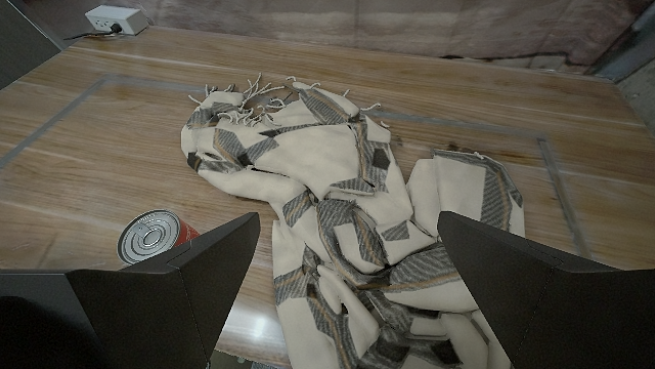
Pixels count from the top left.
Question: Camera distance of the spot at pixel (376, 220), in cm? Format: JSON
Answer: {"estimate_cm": 34.9}

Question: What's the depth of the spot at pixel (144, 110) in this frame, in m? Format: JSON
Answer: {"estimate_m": 0.524}

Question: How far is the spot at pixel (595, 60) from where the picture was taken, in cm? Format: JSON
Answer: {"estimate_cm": 56.6}

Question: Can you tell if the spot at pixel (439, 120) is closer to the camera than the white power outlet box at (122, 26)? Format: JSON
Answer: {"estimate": true}

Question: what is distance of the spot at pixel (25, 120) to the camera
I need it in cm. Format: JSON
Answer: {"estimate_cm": 50.7}

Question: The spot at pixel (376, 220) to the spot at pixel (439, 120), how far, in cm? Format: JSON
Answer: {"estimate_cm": 30.2}

